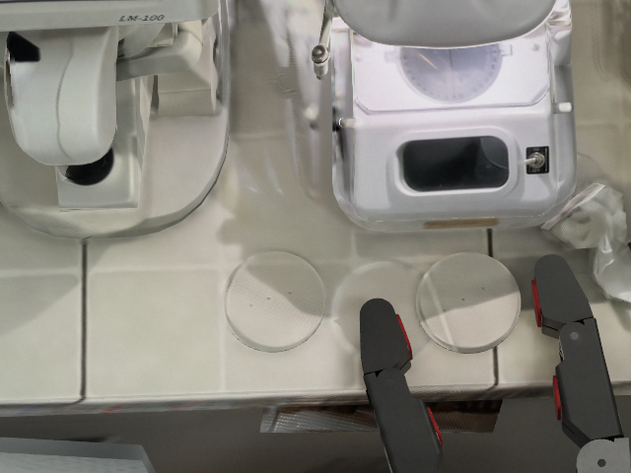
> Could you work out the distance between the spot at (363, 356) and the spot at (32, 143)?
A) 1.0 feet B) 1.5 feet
A) 1.0 feet
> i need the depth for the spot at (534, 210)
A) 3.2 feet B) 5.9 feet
B) 5.9 feet
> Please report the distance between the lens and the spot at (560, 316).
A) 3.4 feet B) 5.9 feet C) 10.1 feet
B) 5.9 feet
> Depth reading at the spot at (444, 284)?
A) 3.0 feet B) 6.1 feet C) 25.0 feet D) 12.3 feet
B) 6.1 feet
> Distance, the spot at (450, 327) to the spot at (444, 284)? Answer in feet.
0.1 feet
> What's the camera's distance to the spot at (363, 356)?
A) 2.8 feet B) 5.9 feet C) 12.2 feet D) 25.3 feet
B) 5.9 feet
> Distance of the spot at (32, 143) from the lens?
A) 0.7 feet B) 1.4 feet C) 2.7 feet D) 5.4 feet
D) 5.4 feet
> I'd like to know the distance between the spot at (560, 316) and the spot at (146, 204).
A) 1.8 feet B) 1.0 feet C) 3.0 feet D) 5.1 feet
B) 1.0 feet
